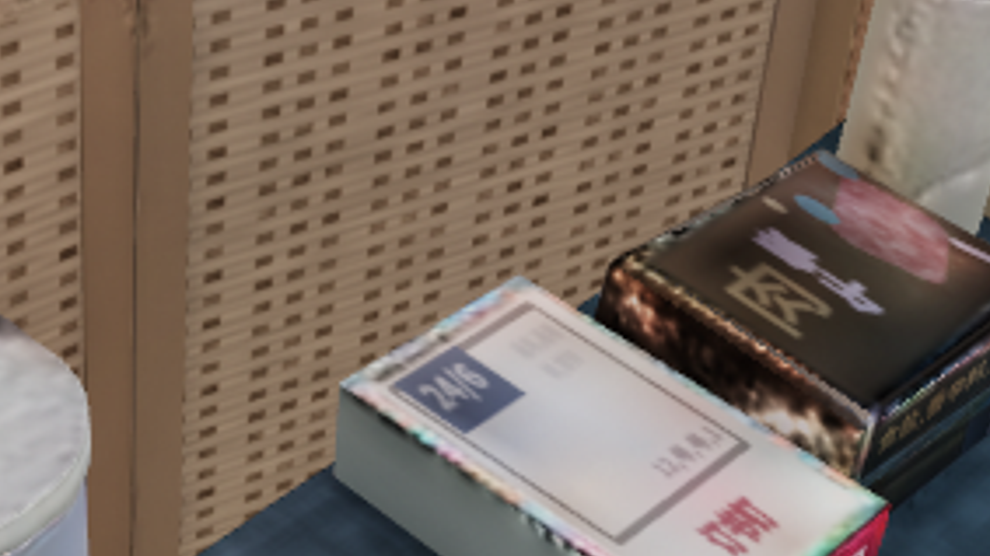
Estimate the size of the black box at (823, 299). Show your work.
Real size ~ 8.9 cm
Endpoints: (689, 217), (979, 395)
Size in pixels = sqrt((979 - 689)**2 + (395 - 217)**2) = 340 px
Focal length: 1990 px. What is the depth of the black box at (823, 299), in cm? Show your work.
Distance from the camera = focal length * real size / size in pixels = 1990 * 8.9 / 340 = 52.1 cm
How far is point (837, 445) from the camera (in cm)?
48.4
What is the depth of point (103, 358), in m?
1.137
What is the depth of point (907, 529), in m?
0.519
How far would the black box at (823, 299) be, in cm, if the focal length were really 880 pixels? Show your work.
Distance from the camera = focal length * real size / size in pixels = 880 * 8.9 / 340 = 23.0 cm
